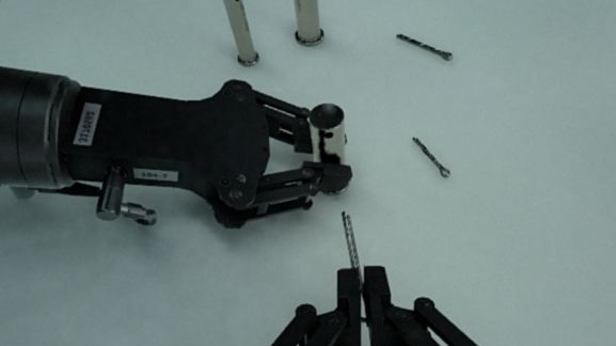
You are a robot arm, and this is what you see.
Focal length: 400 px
What's the range from the camera to the spot at pixel (242, 47)? No need to be exact. Say it as you would aloud.
thirty-three centimetres
What's the range from the camera to the spot at pixel (391, 181)? No need to be exact. Say it as you would aloud.
twenty-seven centimetres
What's the range from the camera to the spot at pixel (35, 12)? No need to be exact. Say it as you would aloud.
forty-one centimetres
What's the range from the camera to the spot at pixel (257, 296)? No need to be exact. Say it as you would aloud.
twenty-three centimetres
What's the range from the camera to the spot at pixel (120, 324)? No need to be exact. Say it as you would aloud.
twenty-three centimetres
What's the range from the camera to the spot at pixel (247, 285)? No need to be exact. Say it as you would aloud.
twenty-four centimetres
